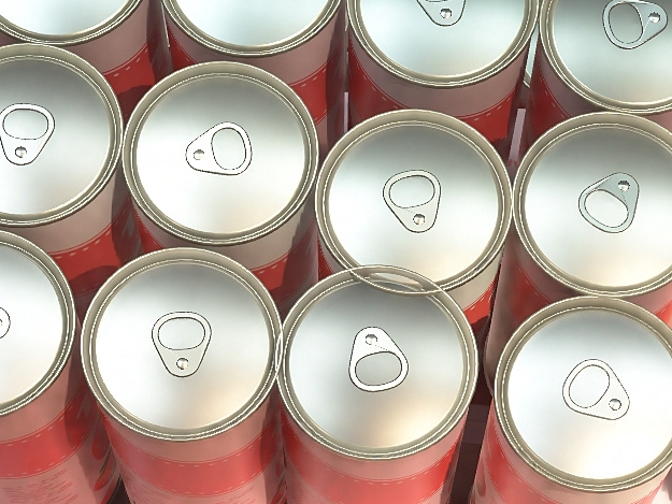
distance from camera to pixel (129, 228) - 103.2 centimetres
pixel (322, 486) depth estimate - 99.2 centimetres
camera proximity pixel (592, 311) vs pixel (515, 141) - pixel (592, 311)
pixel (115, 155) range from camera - 96.3 centimetres
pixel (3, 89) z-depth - 97.2 centimetres
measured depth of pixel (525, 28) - 98.6 centimetres
